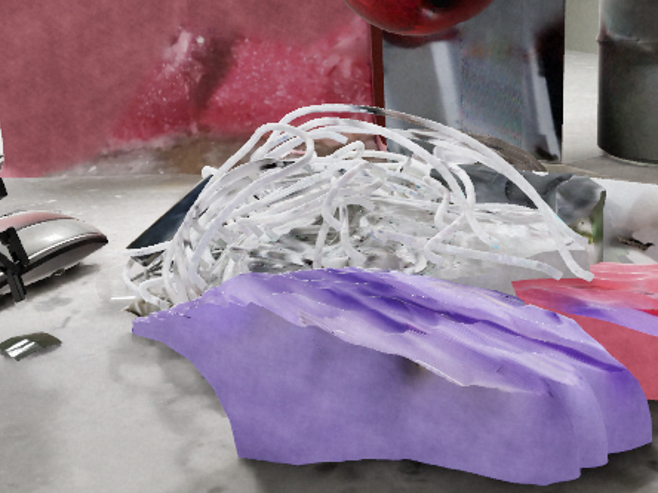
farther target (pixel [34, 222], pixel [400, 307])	pixel [34, 222]
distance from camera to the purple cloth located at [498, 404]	711 millimetres
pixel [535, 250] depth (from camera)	928 millimetres
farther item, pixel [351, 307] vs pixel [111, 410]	pixel [111, 410]
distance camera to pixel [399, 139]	984 millimetres
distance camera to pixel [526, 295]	875 millimetres
